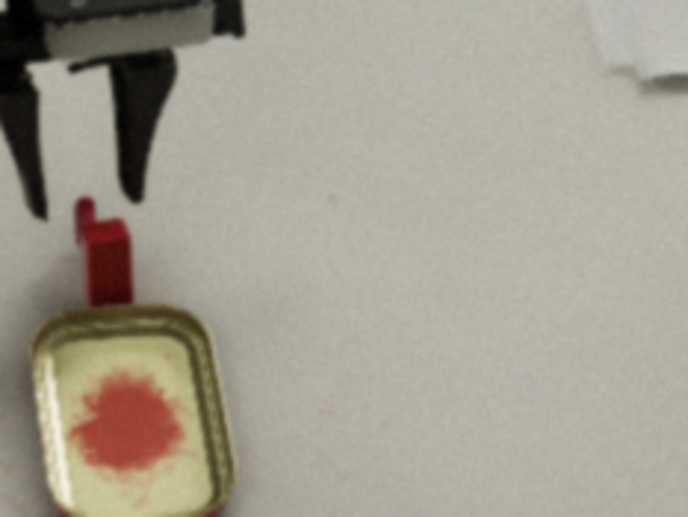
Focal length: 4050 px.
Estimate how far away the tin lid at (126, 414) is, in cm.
187.3
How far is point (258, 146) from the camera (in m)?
2.007
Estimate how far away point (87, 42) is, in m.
1.803
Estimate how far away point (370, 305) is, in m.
1.926
